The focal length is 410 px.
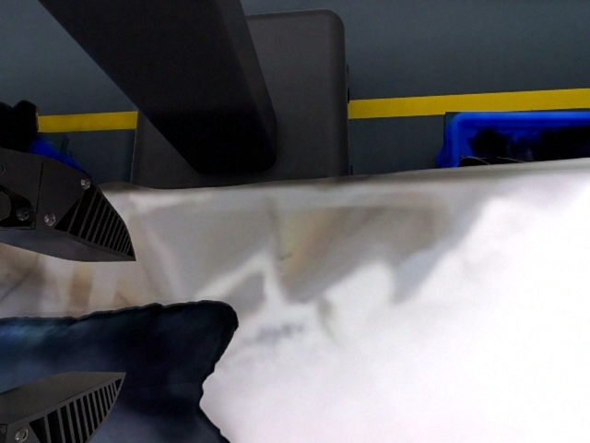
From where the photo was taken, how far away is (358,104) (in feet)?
3.677

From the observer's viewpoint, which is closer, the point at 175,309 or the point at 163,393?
the point at 163,393

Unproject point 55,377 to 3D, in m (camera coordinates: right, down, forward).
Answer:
(-0.091, 0.060, 0.156)

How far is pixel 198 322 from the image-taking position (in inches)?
11.24

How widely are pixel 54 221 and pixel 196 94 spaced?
0.471 m

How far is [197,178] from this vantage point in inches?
33.17

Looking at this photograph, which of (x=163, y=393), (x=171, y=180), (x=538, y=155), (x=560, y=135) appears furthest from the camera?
(x=538, y=155)

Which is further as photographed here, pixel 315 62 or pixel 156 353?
pixel 315 62

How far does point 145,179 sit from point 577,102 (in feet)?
3.555

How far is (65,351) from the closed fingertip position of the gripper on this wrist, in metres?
0.139

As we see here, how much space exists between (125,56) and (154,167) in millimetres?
400

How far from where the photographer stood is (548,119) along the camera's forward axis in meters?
0.865

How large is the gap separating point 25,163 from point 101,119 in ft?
4.026

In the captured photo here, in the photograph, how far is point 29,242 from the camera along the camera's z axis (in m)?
0.136

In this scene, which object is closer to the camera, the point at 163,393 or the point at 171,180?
the point at 163,393

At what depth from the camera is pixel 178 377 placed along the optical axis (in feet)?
0.835

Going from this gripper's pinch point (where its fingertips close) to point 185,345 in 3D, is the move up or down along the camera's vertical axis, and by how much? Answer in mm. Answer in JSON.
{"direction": "down", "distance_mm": 42}

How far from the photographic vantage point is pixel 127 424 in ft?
0.869

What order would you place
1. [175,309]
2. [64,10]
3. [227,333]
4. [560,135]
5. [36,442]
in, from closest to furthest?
[36,442] < [227,333] < [175,309] < [64,10] < [560,135]

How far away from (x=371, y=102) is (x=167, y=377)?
1.002m

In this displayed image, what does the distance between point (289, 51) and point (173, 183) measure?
38.0 cm

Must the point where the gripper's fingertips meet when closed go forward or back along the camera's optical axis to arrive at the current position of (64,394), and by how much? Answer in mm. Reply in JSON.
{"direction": "back", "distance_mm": 40}

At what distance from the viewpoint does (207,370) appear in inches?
10.06

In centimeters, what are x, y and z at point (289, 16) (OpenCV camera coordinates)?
(-1.3, -46.1, 91.8)

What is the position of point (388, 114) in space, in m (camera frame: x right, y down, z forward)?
(0.253, -0.288, 1.103)

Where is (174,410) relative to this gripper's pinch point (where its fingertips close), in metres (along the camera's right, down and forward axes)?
(0.005, 0.080, 0.085)

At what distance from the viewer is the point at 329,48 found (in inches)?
34.92
